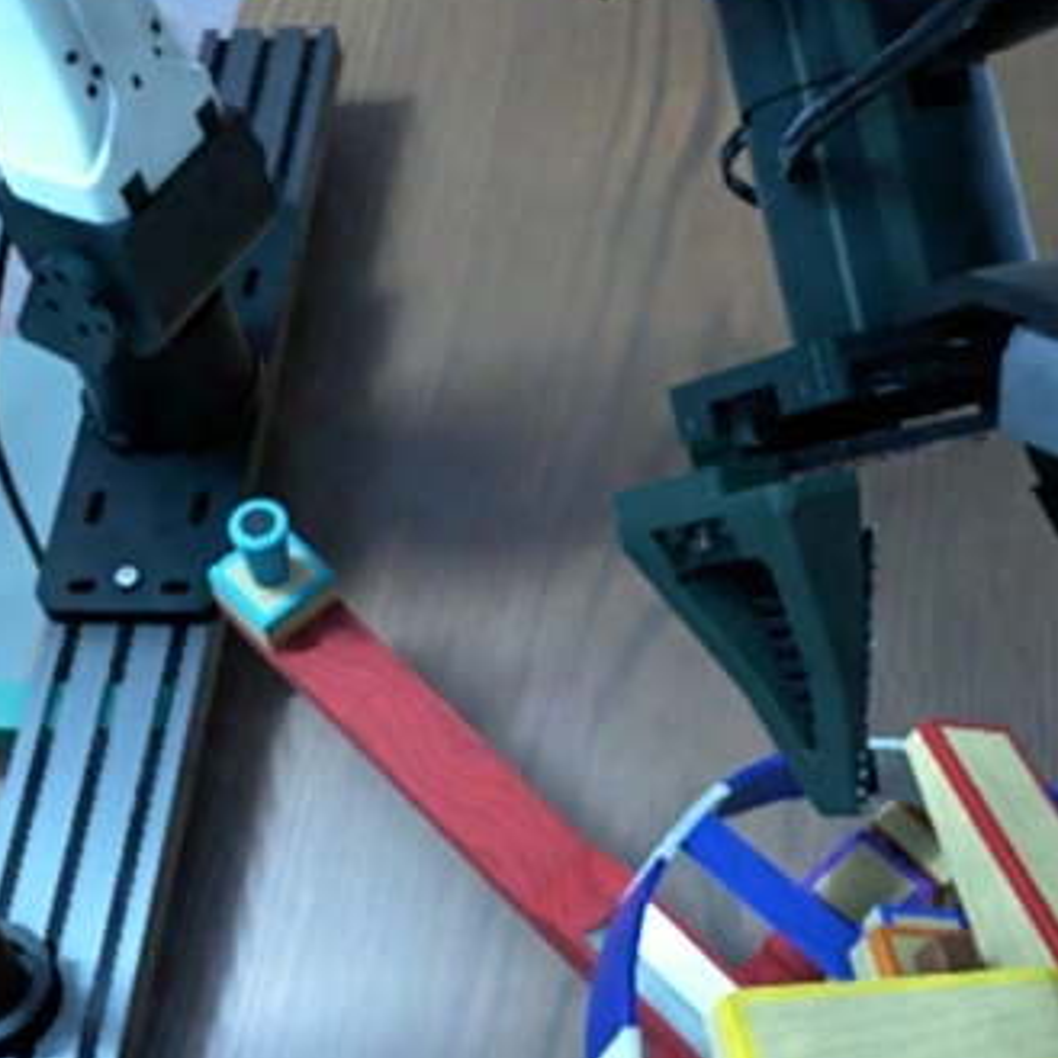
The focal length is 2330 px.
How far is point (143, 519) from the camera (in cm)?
85.8
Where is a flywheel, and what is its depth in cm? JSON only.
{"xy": [615, 988], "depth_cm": 61.9}
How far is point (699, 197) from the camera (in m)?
1.007
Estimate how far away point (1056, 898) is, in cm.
63.7
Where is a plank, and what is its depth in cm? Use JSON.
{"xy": [435, 779], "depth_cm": 77.3}
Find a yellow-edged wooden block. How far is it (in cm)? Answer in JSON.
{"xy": [995, 1024], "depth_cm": 59.6}
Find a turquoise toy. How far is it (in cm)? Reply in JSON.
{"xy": [278, 590], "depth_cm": 80.0}
